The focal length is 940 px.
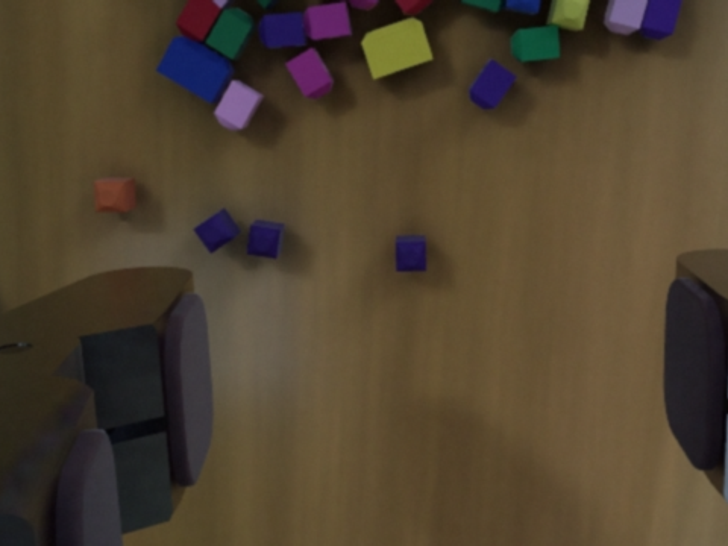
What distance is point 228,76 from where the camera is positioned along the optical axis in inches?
9.69

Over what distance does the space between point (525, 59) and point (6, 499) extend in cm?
18.5

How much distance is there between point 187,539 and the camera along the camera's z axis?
11.08 inches

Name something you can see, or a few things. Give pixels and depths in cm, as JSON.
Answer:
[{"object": "loose magenta brick", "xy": [331, 17], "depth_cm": 23.8}, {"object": "loose blue brick", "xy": [187, 56], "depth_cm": 24.2}, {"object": "loose pink brick", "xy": [232, 103], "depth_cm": 24.4}, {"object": "loose red brick", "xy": [207, 11], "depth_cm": 24.0}, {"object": "loose yellow brick", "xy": [390, 40], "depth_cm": 23.9}]

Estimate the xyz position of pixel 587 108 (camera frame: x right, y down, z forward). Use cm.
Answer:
(6.0, -4.4, 24.9)

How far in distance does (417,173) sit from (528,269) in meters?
0.041

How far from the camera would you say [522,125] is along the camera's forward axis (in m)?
0.251

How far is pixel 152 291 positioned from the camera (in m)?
0.167

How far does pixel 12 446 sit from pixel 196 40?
16.6 cm

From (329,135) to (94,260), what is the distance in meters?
0.074

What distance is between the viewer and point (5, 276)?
267 millimetres

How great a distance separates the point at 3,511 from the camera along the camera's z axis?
0.083 metres

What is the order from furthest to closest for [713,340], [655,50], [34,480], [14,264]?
[14,264] > [655,50] > [713,340] > [34,480]

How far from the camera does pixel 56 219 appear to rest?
26.2 centimetres

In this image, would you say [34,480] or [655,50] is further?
[655,50]

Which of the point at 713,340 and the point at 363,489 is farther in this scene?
the point at 363,489

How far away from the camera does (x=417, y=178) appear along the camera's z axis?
0.837ft

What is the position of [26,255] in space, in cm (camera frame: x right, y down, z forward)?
(-9.4, -0.5, 26.5)
